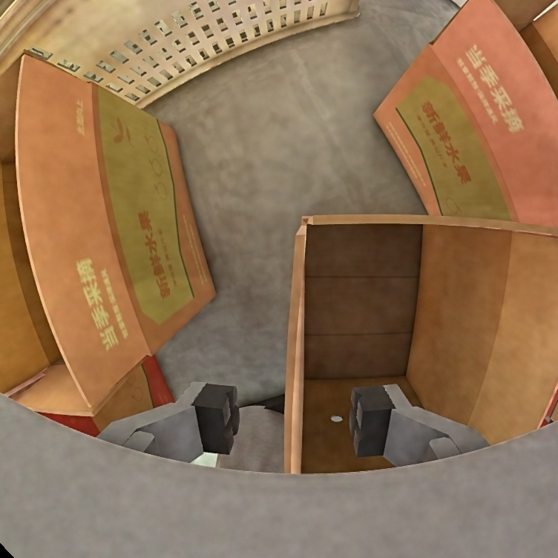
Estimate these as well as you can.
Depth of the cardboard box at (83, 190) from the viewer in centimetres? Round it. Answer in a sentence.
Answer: It's 17 cm away.
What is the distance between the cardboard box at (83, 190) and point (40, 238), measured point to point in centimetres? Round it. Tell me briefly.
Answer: ~6 cm
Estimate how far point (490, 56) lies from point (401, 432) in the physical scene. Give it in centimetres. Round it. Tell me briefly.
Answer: Just about 21 cm.
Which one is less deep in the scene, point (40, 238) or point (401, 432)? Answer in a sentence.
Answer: I'd say point (401, 432).
